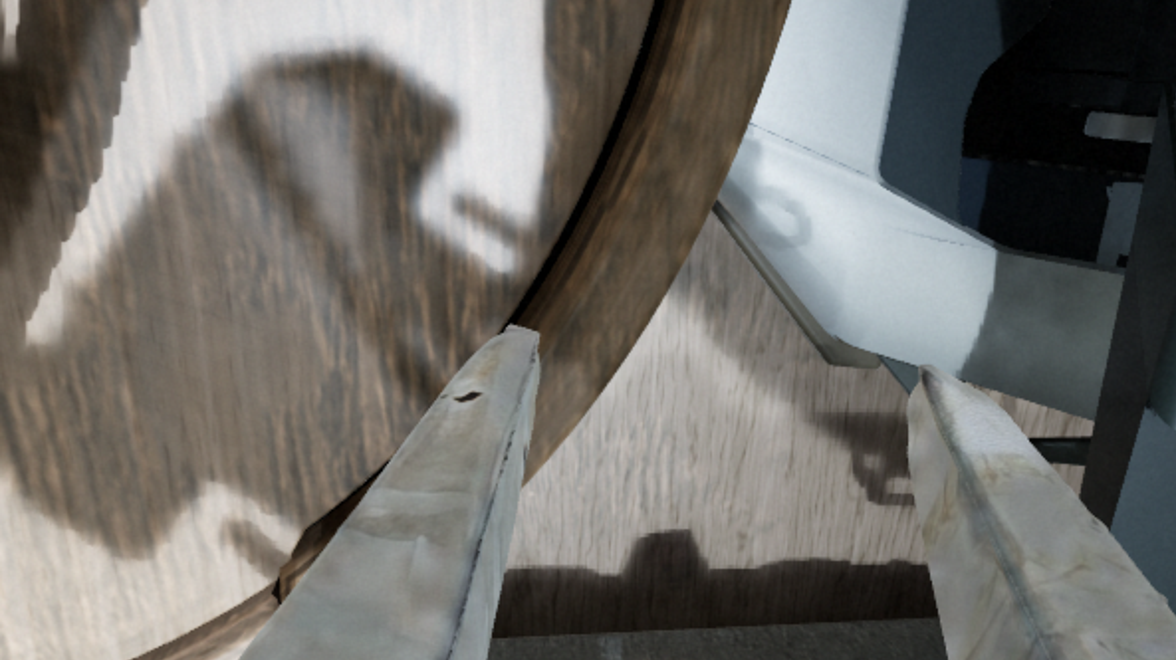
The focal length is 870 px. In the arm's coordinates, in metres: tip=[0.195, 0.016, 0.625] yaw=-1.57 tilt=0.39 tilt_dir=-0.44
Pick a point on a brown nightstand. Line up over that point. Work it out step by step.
Brown nightstand: pixel (637, 197)
Going straight down, the gripper lands at: (538, 119)
Gap right in the image ~ -0.011 m (as if seen from straight overhead; perspective puts the point's pixel right of the landing spot)
Gap up in the image ~ 0.019 m (as if seen from straight overhead; perspective puts the point's pixel below the landing spot)
Image right, in the arm's axes = (cos(yaw), sin(yaw)) = (cos(-1.57), sin(-1.57)) = (0.001, -1.000)
Image up, in the arm's axes = (-sin(yaw), cos(yaw)) = (1.000, 0.001)
Move = gap right * image right + gap up * image up = -0.011 * (0.001, -1.000) + 0.019 * (1.000, 0.001) = (0.019, 0.011) m
New position = tip + move = (0.195, 0.016) + (0.019, 0.011) = (0.214, 0.027) m
Length of the move = sqrt(0.019**2 + 0.011**2) = 0.022 m
Already lined up (within 0.02 m)? 0.022 >= 0.02, so no
